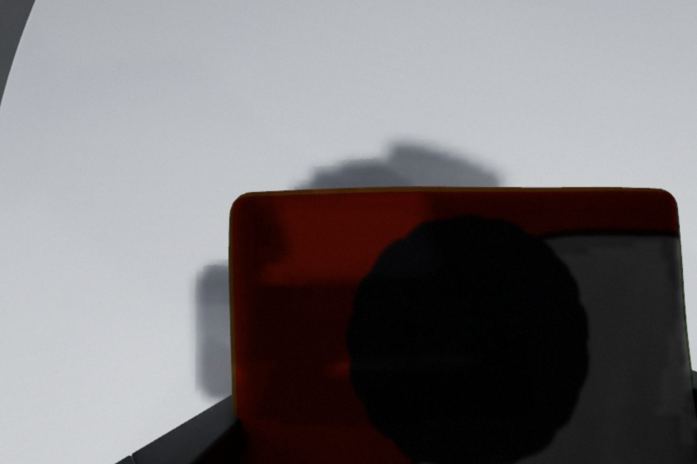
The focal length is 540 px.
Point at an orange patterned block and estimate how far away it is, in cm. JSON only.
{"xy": [405, 366], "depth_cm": 8.4}
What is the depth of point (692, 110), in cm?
31.9
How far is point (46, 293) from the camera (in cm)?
29.8
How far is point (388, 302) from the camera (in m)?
0.085
